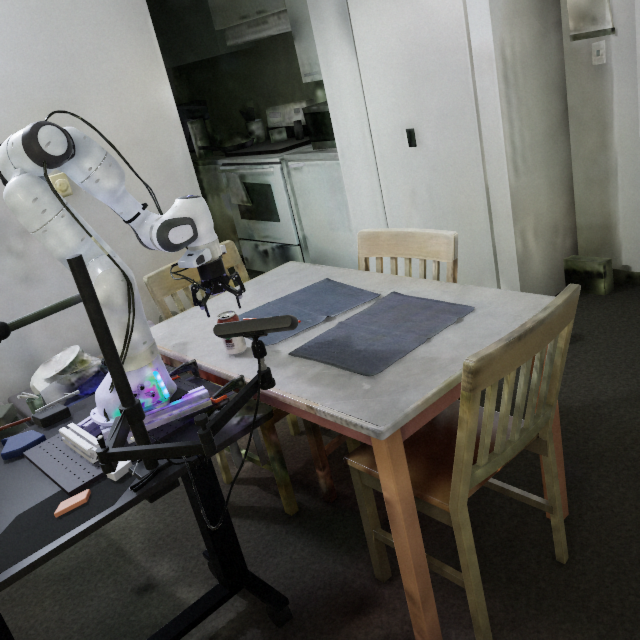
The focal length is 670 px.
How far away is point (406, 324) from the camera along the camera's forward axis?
1.905m

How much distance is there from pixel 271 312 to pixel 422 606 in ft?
3.325

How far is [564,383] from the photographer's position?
2851 mm

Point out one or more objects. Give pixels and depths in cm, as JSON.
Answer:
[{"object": "placemat", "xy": [401, 314], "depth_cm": 197.8}, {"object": "small blue case", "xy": [17, 441], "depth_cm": 176.2}, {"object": "chair", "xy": [438, 452], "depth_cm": 182.9}]

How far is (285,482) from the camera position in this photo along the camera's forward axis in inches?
93.99

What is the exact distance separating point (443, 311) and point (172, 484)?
893mm

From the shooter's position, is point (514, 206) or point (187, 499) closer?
point (187, 499)

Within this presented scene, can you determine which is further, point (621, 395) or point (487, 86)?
point (487, 86)

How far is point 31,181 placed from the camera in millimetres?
1481

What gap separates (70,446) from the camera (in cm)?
168.4

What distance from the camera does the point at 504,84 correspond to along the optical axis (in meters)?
3.104

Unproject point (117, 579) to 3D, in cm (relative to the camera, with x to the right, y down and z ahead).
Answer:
(-70.2, 89.9, 232.5)

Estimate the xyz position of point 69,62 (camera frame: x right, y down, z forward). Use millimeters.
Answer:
(-1062, -1092, 2846)

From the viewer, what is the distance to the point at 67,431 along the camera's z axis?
1687 millimetres

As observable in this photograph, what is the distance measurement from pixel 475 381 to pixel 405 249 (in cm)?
104.1

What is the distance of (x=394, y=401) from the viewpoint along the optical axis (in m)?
1.535

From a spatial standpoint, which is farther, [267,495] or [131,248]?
[131,248]

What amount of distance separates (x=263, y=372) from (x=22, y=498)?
2.197 ft
